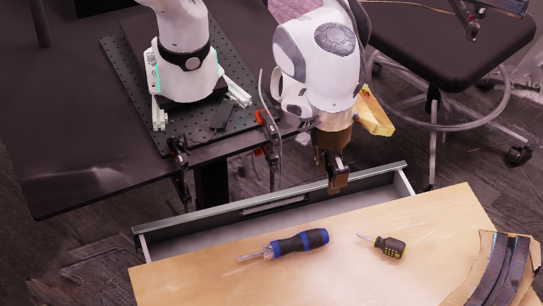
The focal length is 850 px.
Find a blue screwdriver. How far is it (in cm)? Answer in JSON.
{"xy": [276, 246], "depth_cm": 160.7}
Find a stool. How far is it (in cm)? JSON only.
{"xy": [457, 67], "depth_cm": 254.0}
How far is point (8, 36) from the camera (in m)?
2.19
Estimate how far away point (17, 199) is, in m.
2.83
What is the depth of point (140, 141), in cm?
197.9
